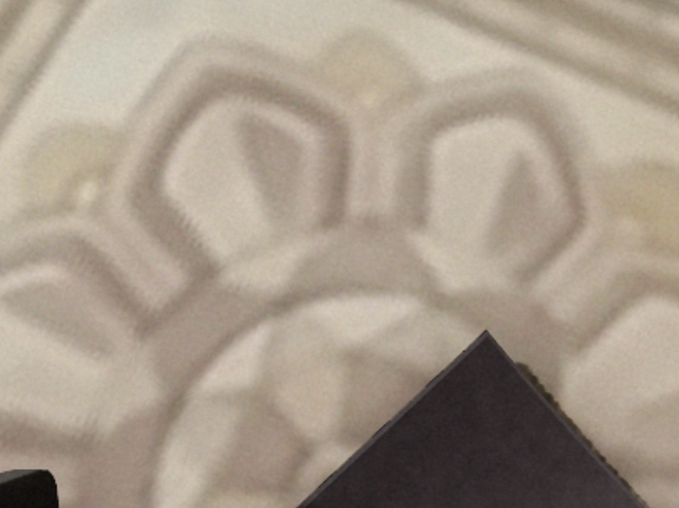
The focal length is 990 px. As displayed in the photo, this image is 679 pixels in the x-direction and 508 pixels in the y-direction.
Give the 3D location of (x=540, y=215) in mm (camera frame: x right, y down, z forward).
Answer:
(28, -5, 137)

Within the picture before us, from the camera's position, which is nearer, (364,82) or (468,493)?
(468,493)

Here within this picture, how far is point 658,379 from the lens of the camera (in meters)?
0.127

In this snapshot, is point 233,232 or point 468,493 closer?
point 468,493

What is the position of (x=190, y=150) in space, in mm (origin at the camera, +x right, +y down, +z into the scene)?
(-21, -15, 144)

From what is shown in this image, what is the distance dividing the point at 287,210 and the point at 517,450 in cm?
4.9

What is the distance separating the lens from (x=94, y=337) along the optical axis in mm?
137

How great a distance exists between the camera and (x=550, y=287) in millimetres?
133

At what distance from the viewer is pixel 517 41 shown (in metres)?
0.146

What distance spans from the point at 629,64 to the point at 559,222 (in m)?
0.027

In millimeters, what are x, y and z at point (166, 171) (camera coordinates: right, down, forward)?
(-24, -12, 144)

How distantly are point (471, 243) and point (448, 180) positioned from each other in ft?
0.033

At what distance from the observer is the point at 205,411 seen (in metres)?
0.132

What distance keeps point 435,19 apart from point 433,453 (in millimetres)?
69

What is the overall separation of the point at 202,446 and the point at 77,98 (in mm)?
55

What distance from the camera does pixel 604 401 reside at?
0.416ft

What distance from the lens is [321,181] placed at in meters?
0.141

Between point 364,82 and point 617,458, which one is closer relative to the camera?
point 617,458

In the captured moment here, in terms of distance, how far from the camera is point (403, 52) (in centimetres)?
14.7

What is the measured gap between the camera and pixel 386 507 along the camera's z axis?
0.360ft

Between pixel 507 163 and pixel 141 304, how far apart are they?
0.178 feet
